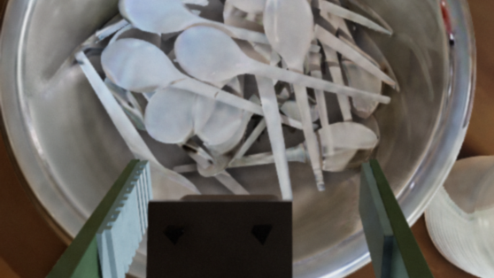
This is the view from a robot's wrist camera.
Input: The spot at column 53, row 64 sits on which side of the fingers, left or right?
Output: Left
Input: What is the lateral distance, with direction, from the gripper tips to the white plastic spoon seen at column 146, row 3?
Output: 3.7 inches left
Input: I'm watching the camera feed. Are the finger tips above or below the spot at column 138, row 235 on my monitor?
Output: Above
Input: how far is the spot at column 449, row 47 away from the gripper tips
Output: 7.0 inches
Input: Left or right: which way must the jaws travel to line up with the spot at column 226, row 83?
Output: Left
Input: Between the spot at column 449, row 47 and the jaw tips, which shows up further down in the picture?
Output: The jaw tips
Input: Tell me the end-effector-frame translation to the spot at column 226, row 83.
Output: 1.3 inches left, then 0.7 inches down, then 6.7 inches forward
